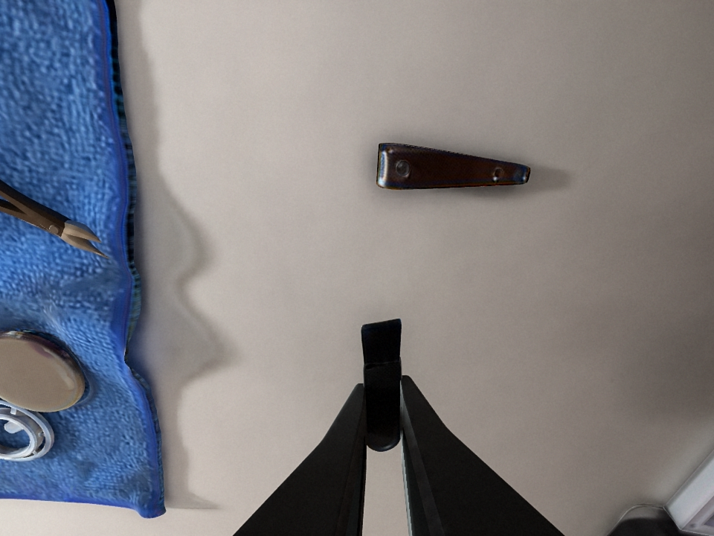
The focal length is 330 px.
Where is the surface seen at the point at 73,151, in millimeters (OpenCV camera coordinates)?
(-89, -37, 116)

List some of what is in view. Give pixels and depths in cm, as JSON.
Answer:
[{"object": "plastic movement ring", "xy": [27, 419], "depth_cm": 16.3}, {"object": "nail clipper", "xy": [480, 172], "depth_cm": 10.4}, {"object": "small brown pliers", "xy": [34, 209], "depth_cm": 11.9}, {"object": "small black brush", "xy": [374, 335], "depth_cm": 9.4}]

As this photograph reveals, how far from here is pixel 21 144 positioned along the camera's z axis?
0.116 meters

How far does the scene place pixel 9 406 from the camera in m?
0.160

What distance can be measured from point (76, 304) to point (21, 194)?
0.040 metres

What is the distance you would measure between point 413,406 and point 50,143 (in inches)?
5.41

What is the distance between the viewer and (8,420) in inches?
6.34

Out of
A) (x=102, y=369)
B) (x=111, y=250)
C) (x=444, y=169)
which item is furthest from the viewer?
(x=102, y=369)

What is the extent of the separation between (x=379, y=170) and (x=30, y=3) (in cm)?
10.6

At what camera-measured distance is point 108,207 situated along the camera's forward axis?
0.393 ft

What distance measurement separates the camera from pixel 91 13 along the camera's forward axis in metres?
0.100

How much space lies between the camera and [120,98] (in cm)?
10.9

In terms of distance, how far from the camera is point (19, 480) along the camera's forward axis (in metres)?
0.187

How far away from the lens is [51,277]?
133 millimetres

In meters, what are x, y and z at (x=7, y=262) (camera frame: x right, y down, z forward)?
(-0.125, -0.002, 0.134)

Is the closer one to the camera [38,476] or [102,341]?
[102,341]

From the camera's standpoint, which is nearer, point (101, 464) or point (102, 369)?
point (102, 369)

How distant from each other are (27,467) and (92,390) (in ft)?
0.226
